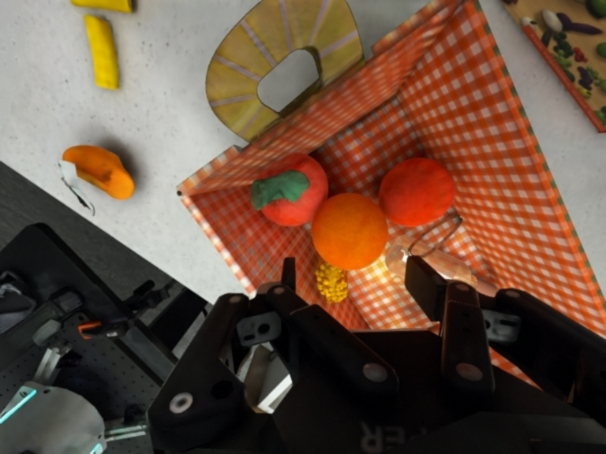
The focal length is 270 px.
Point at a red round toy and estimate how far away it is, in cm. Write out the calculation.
Location: (411, 191)
Opposite edges: (417, 157), (417, 226)
Apparent size = 226 - 157 = 69 px
Actual size ≈ 5.2 cm
Depth = focal length · actual size / apparent size = 270 · 5.2 / 69 = 20.3 cm
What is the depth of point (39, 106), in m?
0.256
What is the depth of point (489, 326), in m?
0.116
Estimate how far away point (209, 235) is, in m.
0.169
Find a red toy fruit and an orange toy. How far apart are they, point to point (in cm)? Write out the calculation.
Red toy fruit: pixel (298, 175), depth ≈ 19.0 cm
Orange toy: pixel (349, 216), depth ≈ 18.7 cm
Offset across the image ≈ 4.6 cm
Depth offset = 19.0 - 18.7 = 0.3 cm
Distance = √(offset across the image² + depth offset²) = √(4.6² + 0.3²) = 4.6 cm
